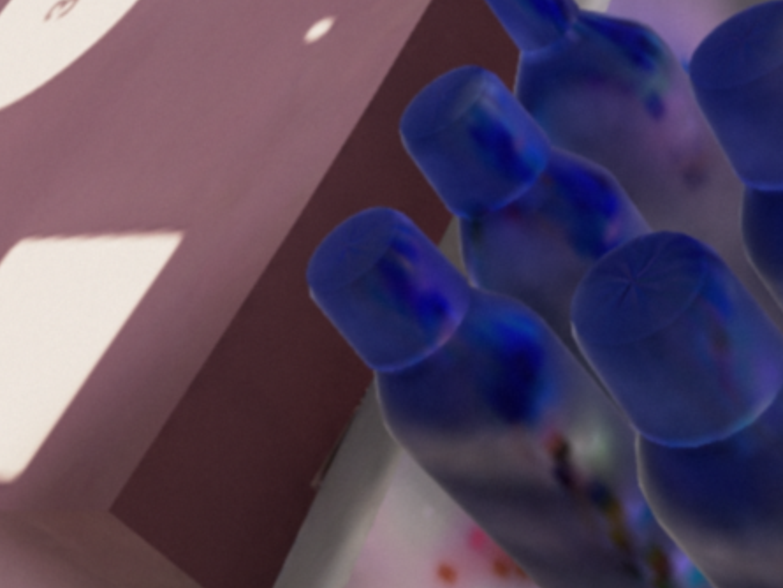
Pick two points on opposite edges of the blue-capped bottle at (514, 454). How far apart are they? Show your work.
Real size ≈ 2.4 cm
Opposite edges: (461, 508), (592, 378)
Apparent size = √((592 − 461)² + (508 − 378)²) = 185 px
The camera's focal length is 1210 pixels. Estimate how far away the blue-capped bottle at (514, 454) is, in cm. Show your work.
Distance = focal length × real size / apparent size = 1210 × 2.4 / 185 = 15.7 cm
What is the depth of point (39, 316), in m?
0.26
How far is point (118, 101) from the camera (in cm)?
31.6
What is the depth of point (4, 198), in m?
0.32
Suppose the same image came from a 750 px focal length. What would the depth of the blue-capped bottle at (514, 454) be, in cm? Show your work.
Distance = focal length × real size / apparent size = 750 × 2.4 / 185 = 9.7 cm
